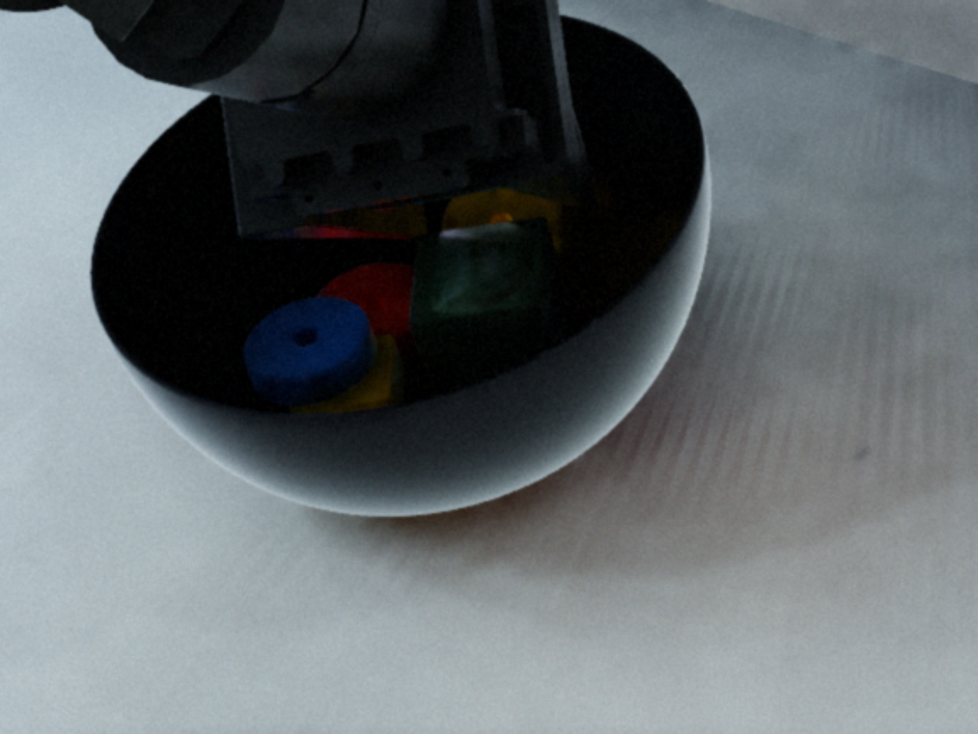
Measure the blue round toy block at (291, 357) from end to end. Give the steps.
True size ≈ 3.6 cm
Endpoints: (248, 372), (371, 331)
Size in the image = √((371 - 248)² + (372 - 331)²) = 130 px
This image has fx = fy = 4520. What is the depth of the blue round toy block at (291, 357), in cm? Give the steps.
Distance from the camera = focal length · true size / size in the image = 4520 · 3.6 / 130 = 125.2 cm
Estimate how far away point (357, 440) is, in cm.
116.7
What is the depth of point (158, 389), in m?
1.193
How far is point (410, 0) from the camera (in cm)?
116.4
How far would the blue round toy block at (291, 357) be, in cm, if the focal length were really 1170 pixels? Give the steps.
Distance from the camera = focal length · true size / size in the image = 1170 · 3.6 / 130 = 32.4 cm
